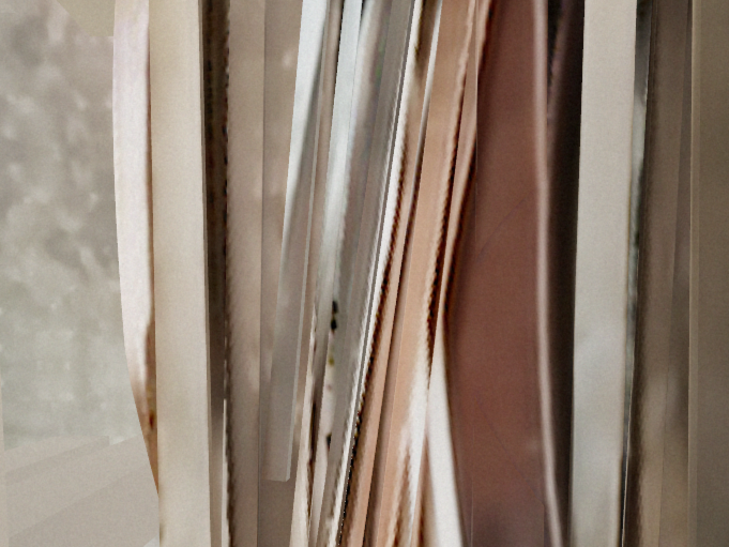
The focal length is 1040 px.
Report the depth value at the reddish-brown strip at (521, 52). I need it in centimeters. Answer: 42.8
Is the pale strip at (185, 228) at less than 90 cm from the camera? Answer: Yes.
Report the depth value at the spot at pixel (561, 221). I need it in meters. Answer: 0.420
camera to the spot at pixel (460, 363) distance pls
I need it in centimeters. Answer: 41.9
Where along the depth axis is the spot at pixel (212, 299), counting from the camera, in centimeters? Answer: 43.2
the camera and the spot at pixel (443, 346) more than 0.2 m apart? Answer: Yes.
